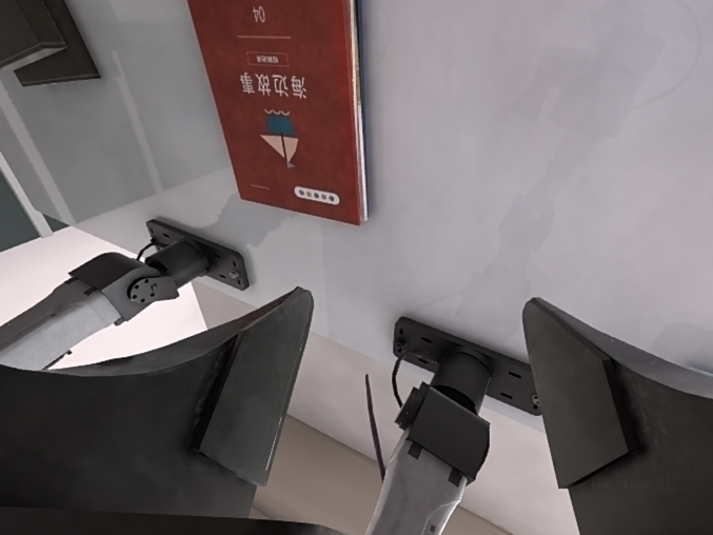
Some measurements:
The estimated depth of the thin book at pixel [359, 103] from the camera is 0.324 m.
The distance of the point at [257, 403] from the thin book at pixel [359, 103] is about 0.288 m.
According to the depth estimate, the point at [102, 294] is 0.494 m from the camera.
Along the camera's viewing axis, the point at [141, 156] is 0.575 m out.
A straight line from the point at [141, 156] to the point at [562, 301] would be 0.599 m long.
